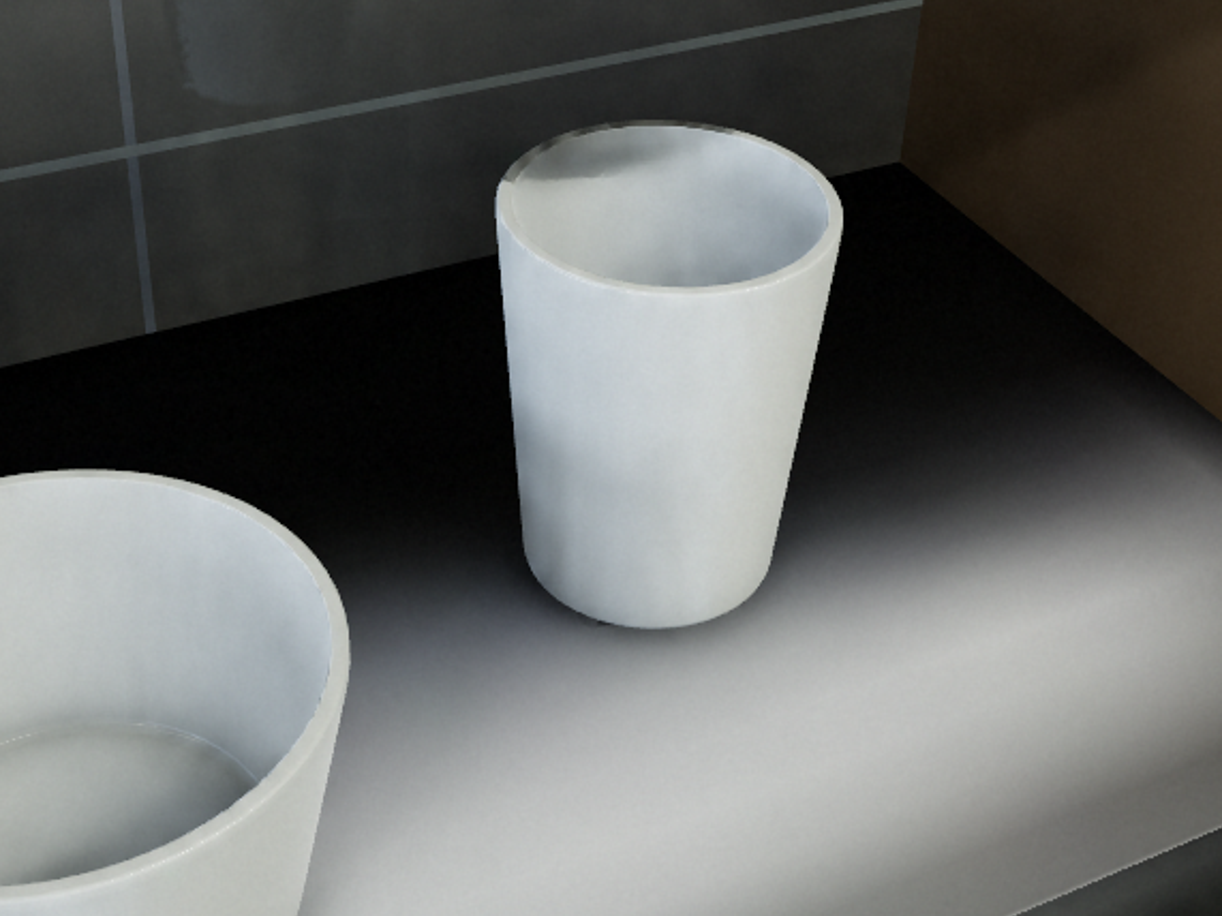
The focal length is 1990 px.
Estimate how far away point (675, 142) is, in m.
0.515
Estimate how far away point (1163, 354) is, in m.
0.626
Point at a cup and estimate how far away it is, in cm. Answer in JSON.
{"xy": [638, 426], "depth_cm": 47.2}
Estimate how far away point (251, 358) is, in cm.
61.1
